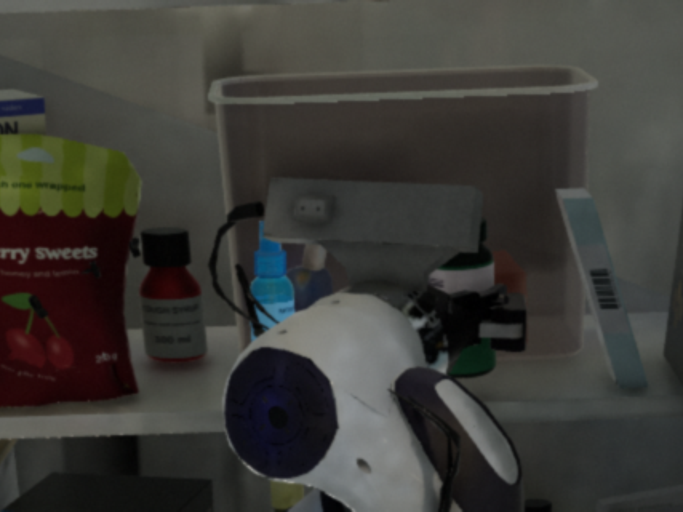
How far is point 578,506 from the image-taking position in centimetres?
173.1

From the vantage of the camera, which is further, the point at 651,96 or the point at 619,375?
the point at 651,96

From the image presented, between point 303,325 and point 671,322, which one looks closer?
point 303,325

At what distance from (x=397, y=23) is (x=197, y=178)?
0.203 m

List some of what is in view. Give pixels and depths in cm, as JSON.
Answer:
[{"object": "slim carton", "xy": [576, 224], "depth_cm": 143.5}]

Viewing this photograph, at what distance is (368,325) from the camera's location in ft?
3.836

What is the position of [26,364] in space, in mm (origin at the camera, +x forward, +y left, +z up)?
(1444, 219, -75)

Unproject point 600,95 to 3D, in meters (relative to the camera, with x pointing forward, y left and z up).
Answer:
(1.668, -0.208, 0.129)

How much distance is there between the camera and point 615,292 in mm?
1441

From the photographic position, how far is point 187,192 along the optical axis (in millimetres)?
1680

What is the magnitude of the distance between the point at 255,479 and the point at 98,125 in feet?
1.048

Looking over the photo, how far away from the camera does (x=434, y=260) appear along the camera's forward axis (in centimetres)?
125.0

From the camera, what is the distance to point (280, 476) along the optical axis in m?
1.115

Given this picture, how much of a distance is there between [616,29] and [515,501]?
0.612 m

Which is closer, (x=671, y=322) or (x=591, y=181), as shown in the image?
(x=671, y=322)

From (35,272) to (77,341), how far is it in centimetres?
6.7

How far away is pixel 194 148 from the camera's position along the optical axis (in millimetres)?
1673

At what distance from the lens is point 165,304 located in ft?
5.099
